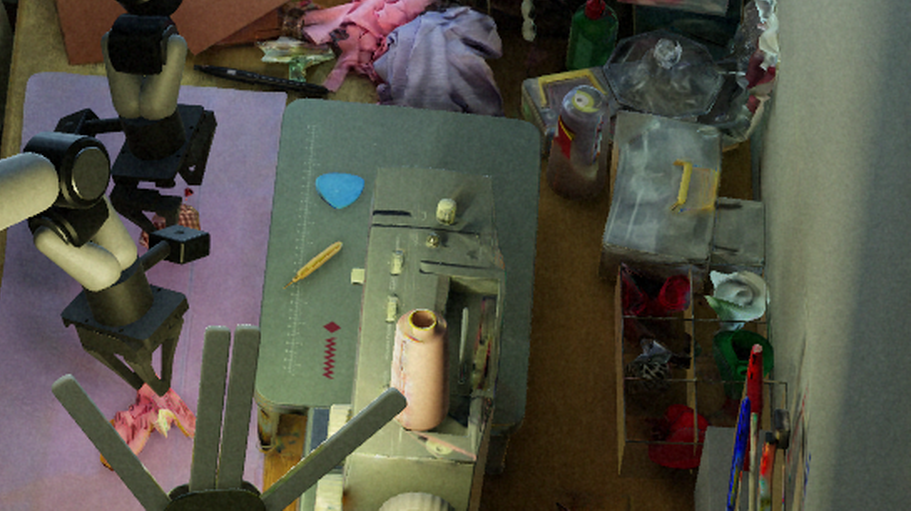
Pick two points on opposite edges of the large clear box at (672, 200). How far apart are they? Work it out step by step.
Actual span ≈ 10.5 cm
Edge pixels: (610, 193), (716, 206)
Span in the image = √((716 - 610)² + (206 - 193)²) = 107 px
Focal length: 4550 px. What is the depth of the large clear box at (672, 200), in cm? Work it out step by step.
Distance from the camera = focal length × actual span / span in the image = 4550 × 10.5 / 107 = 446.5 cm
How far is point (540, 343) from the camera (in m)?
4.409
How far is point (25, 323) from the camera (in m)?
4.387
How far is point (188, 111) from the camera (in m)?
4.384
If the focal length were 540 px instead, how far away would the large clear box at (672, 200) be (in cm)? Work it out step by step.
Distance from the camera = focal length × actual span / span in the image = 540 × 10.5 / 107 = 53.0 cm
